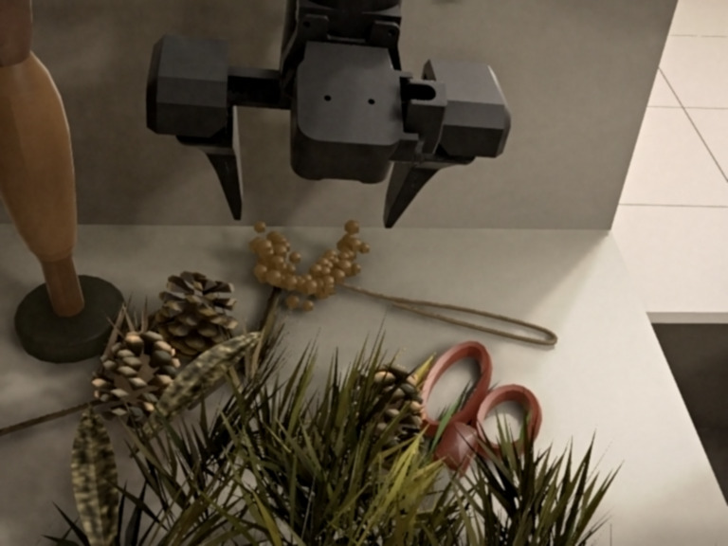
<question>Distance of the gold berry pick @ x=324, y=281 from the lens? [centimeters]</question>
<answer>Approximately 51.8cm.</answer>
<question>What's the camera's distance to point x=321, y=271? [centimeters]</question>
<answer>Around 52.0cm.</answer>
<question>how far away is the brown pinecone @ x=188, y=325 from the camera in this shot
[centimeters]</question>
<answer>Somewhere near 46.5cm.</answer>
<question>What's the camera's distance to point x=349, y=31? [centimeters]</question>
<answer>39.2cm from the camera.</answer>
<question>closer to camera: point x=20, y=21 or point x=466, y=88?</question>
<answer>I'd say point x=20, y=21.</answer>
<question>Looking at this photo, what's the depth of point x=337, y=159? [centimeters]</question>
<answer>37.7cm or so.</answer>
<question>Can you tell how far point x=360, y=2 is from the camera? [centimeters]</question>
<answer>It's 38.4cm away.</answer>
<question>Tell me the distance from the viewpoint to point x=319, y=161. [centimeters]</question>
<answer>37.8cm or so.</answer>
